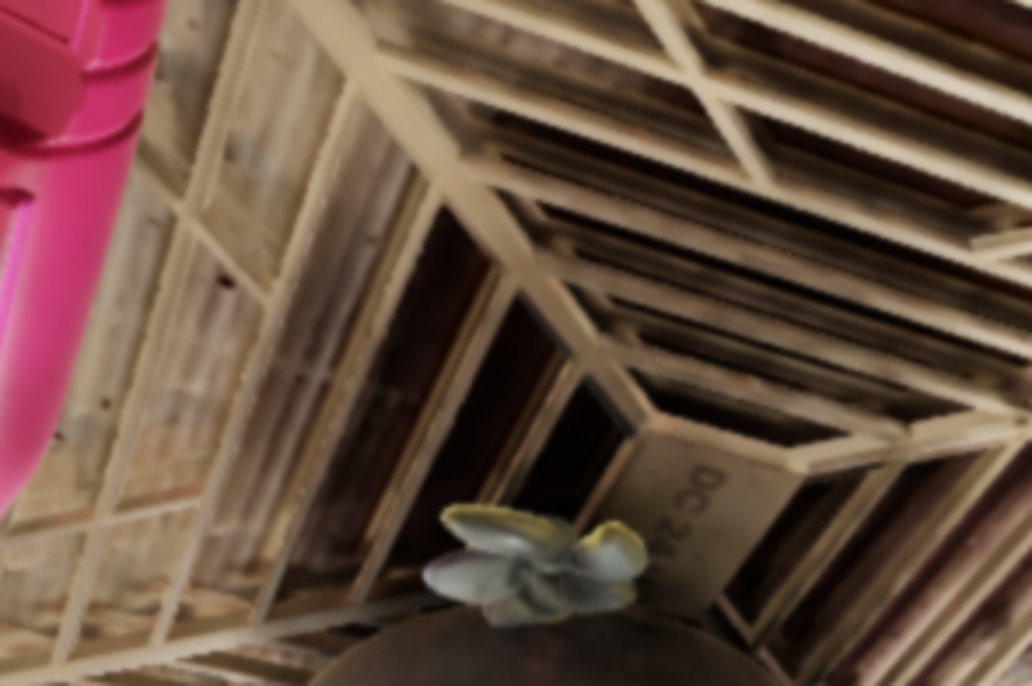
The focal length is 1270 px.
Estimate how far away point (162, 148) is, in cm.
13.8
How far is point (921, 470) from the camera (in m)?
0.169
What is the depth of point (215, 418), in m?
0.162
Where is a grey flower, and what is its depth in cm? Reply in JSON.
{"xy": [509, 558], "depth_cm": 15.3}
